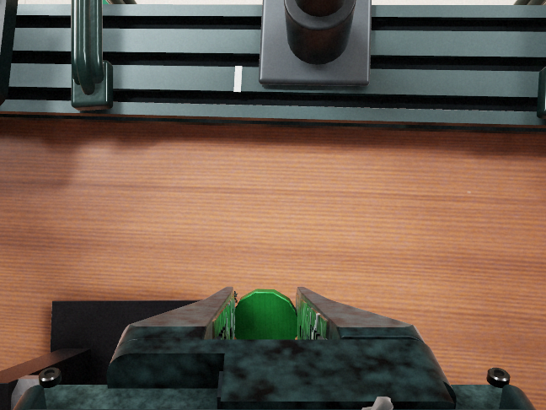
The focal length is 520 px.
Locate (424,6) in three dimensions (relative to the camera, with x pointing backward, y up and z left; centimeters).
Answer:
(-26.2, 9.9, -7.6)

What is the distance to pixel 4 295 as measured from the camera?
281 mm

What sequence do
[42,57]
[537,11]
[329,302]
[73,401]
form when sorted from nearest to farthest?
[73,401] < [329,302] < [537,11] < [42,57]

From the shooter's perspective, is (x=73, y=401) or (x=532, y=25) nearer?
(x=73, y=401)

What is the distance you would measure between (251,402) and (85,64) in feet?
0.68

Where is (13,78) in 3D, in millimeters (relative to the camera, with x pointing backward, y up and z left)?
(-273, 67, 138)

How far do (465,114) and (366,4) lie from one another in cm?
7.3

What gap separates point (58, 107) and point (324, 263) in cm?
16.1

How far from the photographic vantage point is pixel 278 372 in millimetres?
105

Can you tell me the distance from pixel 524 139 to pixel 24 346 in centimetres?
28.3

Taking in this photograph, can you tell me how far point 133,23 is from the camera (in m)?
0.28

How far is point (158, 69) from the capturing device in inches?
10.56

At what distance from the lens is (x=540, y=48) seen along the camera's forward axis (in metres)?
0.26

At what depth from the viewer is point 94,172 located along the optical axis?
28.4 centimetres

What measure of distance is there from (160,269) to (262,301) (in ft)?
0.34

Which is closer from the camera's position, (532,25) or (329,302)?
(329,302)

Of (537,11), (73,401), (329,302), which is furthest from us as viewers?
(537,11)

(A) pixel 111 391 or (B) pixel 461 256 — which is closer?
(A) pixel 111 391

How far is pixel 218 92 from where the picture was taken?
0.27 metres

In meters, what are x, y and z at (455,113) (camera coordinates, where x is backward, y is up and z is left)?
(-0.256, 0.044, -0.088)

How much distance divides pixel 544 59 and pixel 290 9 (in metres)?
0.13

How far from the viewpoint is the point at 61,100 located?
270mm

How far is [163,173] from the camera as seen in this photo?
0.28 m
